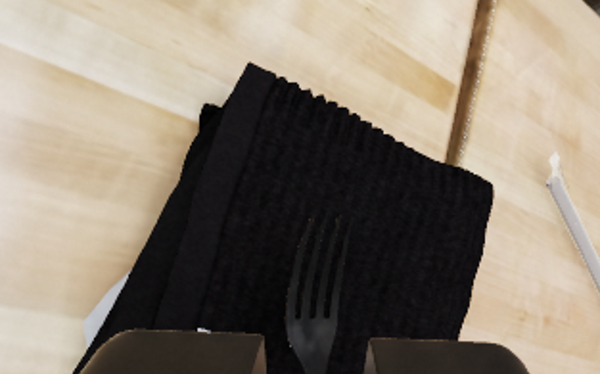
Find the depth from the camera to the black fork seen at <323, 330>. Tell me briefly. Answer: It's 15.5 centimetres away.
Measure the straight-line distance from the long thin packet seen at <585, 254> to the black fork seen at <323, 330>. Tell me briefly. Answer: About 29.7 centimetres apart.
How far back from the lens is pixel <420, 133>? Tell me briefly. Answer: Maybe 27.2 centimetres.
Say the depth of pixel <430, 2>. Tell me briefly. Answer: Pixel <430, 2> sits about 28.6 centimetres away.
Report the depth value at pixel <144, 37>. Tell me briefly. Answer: Pixel <144, 37> sits about 20.6 centimetres away.
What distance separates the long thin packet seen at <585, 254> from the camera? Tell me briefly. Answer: Close to 31.9 centimetres.
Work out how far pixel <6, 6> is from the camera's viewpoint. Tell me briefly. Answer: Roughly 18.6 centimetres from the viewpoint.
